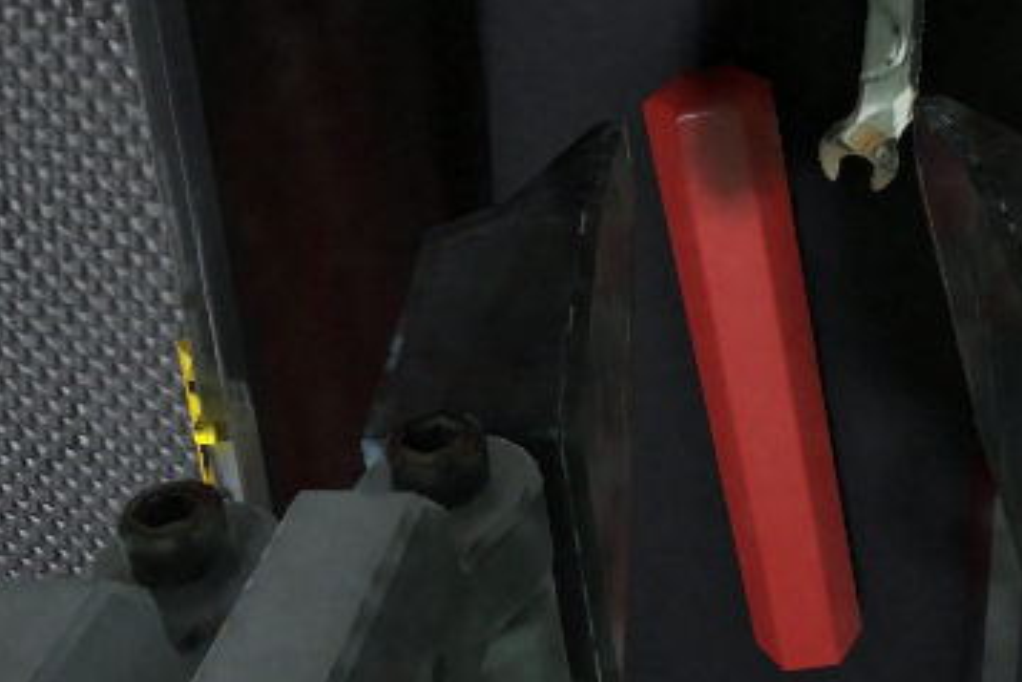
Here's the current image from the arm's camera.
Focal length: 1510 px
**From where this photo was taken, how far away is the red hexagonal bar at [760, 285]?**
29.6 centimeters

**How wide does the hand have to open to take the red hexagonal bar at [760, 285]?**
2.4 centimeters

